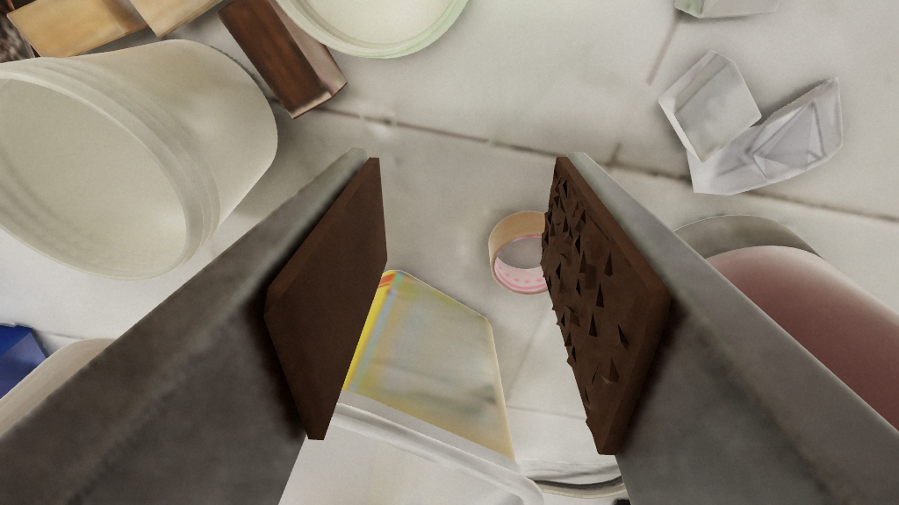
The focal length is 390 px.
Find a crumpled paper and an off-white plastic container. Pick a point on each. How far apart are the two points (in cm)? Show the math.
Crumpled paper: at (795, 135), depth ≈ 13.0 cm
Off-white plastic container: at (85, 130), depth ≈ 12.1 cm
Difference in the image plane ≈ 22.6 cm
Depth difference = 13.0 − 12.1 = 0.9 cm
Straight-line distance = √(difference in the image plane² + depth difference²) = √(22.6² + 0.9²) = 22.6 cm
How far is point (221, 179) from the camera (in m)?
0.106
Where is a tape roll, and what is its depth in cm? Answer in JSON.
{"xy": [516, 283], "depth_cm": 16.5}
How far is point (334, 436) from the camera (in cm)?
21.8
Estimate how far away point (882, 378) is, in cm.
8.9
